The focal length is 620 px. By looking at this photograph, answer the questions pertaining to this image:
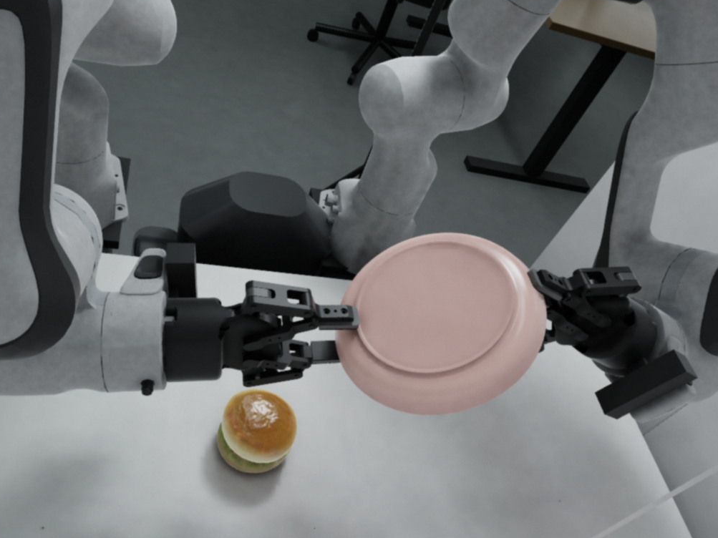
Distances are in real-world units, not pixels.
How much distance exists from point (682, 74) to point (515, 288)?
28.1 cm

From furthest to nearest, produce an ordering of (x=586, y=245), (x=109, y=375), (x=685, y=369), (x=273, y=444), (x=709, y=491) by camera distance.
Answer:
1. (x=586, y=245)
2. (x=709, y=491)
3. (x=273, y=444)
4. (x=685, y=369)
5. (x=109, y=375)

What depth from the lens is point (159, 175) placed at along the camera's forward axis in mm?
2055

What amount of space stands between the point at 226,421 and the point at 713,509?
70.3 cm

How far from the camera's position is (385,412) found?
809 millimetres

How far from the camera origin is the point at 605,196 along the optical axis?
1097 millimetres

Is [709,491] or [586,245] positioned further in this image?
[586,245]

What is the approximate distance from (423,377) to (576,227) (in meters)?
0.751

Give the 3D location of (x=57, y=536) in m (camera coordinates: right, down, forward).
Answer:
(-0.289, 0.257, 0.589)

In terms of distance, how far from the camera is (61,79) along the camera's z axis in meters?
0.395

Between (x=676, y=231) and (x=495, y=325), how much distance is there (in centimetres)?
57.9

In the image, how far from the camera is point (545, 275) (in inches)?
22.12

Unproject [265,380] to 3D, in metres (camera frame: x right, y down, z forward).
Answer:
(-0.091, 0.109, 0.604)

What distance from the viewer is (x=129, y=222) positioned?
1.874 meters

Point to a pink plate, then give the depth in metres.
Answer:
[471, 305], 0.554 metres

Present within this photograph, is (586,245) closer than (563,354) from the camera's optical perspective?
No

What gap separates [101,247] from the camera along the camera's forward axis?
1.714 ft

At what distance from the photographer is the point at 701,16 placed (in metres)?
0.582

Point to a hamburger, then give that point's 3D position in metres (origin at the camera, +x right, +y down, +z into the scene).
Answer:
(266,431), at (-0.100, 0.176, 0.665)
